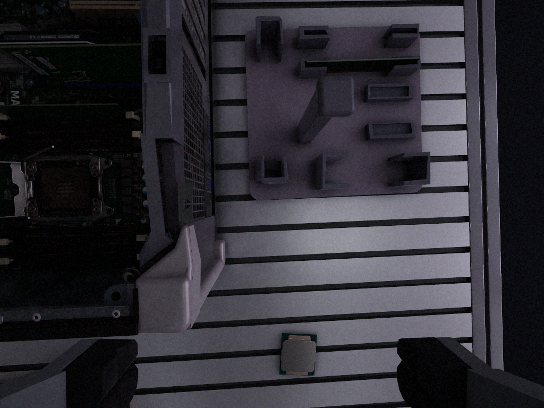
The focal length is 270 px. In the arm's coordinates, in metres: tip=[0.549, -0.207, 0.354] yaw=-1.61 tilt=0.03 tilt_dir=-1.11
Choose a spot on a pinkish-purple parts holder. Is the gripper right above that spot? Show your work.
Pinkish-purple parts holder: pixel (365, 150)
Going straight down, the gripper lands at: (263, 237)
Offset right in the picture ~ 0.131 m
Offset up in the picture ~ 0.110 m
Picture right, in the arm's axes = (cos(yaw), sin(yaw)) = (cos(-1.61), sin(-1.61)) = (-0.039, -0.999)
Picture up, in the arm's axes = (-sin(yaw), cos(yaw)) = (0.999, -0.039)
Move = offset right * picture right + offset up * picture up = 0.131 * (-0.039, -0.999) + 0.110 * (0.999, -0.039) = (0.105, -0.135) m
Target = tip + move = (0.549, -0.207) + (0.105, -0.135) = (0.654, -0.342) m
Distance to move = sqrt(0.105**2 + (-0.135)**2) = 0.171 m
Lined up (within 0.02 m)? 0.171 >= 0.02, so no
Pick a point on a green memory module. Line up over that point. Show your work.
Green memory module: pixel (363, 67)
Going straight down, the gripper lands at: (263, 237)
Offset right in the picture ~ 0.122 m
Offset up in the picture ~ 0.208 m
Picture right, in the arm's axes = (cos(yaw), sin(yaw)) = (cos(-1.61), sin(-1.61)) = (-0.039, -0.999)
Picture up, in the arm's axes = (-sin(yaw), cos(yaw)) = (0.999, -0.039)
Move = offset right * picture right + offset up * picture up = 0.122 * (-0.039, -0.999) + 0.208 * (0.999, -0.039) = (0.203, -0.130) m
Target = tip + move = (0.549, -0.207) + (0.203, -0.130) = (0.752, -0.337) m
Distance to move = sqrt(0.203**2 + (-0.130)**2) = 0.241 m
Already lined up (within 0.02 m)? 0.241 >= 0.02, so no
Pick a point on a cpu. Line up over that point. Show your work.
Cpu: pixel (292, 361)
Going straight down, the gripper lands at: (263, 237)
Offset right in the picture ~ 0.036 m
Offset up in the picture ~ -0.159 m
Picture right, in the arm's axes = (cos(yaw), sin(yaw)) = (cos(-1.61), sin(-1.61)) = (-0.039, -0.999)
Picture up, in the arm's axes = (-sin(yaw), cos(yaw)) = (0.999, -0.039)
Move = offset right * picture right + offset up * picture up = 0.036 * (-0.039, -0.999) + (-0.159) * (0.999, -0.039) = (-0.160, -0.030) m
Target = tip + move = (0.549, -0.207) + (-0.160, -0.030) = (0.389, -0.237) m
Distance to move = sqrt((-0.160)**2 + (-0.030)**2) = 0.163 m
Already lined up (within 0.02 m)? 0.163 >= 0.02, so no
